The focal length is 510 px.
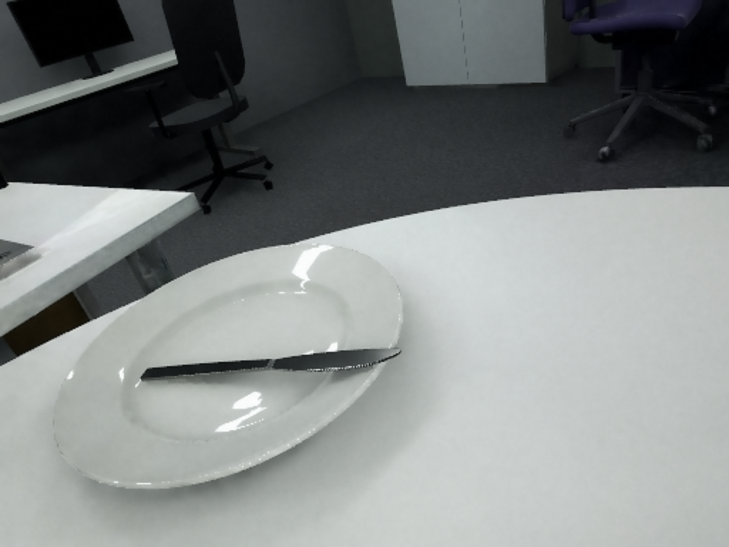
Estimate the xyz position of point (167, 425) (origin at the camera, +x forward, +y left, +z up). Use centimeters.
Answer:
(33.6, 13.1, -10.1)

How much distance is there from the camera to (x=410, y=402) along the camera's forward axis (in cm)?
32.0

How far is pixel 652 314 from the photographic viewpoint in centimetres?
33.8

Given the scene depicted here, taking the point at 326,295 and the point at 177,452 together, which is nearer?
the point at 177,452

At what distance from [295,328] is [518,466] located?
7.64 inches

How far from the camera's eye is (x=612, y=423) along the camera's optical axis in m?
0.275

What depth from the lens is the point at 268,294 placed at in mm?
450

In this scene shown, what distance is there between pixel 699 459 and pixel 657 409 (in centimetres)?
3.3

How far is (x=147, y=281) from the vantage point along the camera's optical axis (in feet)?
2.073

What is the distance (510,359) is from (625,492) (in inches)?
4.17

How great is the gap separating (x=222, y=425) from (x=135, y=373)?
0.107 meters

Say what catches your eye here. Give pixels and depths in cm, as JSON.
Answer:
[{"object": "table knife", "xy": [349, 356], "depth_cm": 32.1}]

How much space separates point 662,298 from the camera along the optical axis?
34.8 centimetres

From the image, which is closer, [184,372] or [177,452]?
[177,452]

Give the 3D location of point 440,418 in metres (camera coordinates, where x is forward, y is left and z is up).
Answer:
(0.304, -0.046, -0.087)

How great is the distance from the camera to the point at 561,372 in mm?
313

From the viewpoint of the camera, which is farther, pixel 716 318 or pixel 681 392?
pixel 716 318

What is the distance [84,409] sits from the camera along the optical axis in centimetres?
34.5
